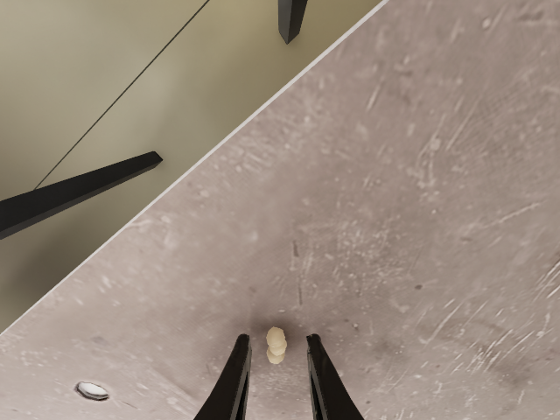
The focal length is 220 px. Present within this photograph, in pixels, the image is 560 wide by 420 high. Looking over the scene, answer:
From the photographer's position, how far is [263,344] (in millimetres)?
119

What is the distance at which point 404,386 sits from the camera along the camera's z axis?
135 millimetres

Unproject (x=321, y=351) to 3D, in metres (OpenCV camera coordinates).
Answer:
(0.017, 0.059, 0.094)

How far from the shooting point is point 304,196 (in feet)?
0.278

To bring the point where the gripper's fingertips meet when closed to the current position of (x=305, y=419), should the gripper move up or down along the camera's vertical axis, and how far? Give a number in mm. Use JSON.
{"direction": "down", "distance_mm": 78}

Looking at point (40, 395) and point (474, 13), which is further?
point (40, 395)

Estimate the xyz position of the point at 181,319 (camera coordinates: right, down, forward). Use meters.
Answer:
(-0.049, 0.055, 0.112)

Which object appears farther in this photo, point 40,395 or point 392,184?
point 40,395

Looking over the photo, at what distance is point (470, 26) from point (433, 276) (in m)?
0.092

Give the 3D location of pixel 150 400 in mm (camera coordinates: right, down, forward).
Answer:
(-82, 120, 141)

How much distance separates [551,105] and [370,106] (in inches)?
2.30

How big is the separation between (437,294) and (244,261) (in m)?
0.091

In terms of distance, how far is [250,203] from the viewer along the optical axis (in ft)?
0.282

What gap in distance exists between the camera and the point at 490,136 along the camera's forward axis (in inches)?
2.99

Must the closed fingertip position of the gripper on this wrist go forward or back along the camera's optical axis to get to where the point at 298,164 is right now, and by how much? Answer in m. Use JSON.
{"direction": "back", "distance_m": 0.030}

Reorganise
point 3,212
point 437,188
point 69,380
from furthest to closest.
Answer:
point 3,212
point 69,380
point 437,188

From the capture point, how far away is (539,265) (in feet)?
0.322

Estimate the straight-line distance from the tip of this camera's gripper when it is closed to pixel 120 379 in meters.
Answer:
0.103

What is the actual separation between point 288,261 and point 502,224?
3.45 inches

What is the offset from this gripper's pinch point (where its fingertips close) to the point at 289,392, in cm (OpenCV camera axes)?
(0.6, 4.8, 2.8)

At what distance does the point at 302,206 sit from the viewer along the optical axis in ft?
0.284

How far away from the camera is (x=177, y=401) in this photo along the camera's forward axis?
0.142 m

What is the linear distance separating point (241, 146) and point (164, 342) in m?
0.112

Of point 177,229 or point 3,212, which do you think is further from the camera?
point 3,212

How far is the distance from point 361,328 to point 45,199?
22.95 inches

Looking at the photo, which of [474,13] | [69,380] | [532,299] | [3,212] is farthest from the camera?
[3,212]

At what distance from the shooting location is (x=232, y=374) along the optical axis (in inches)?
3.24
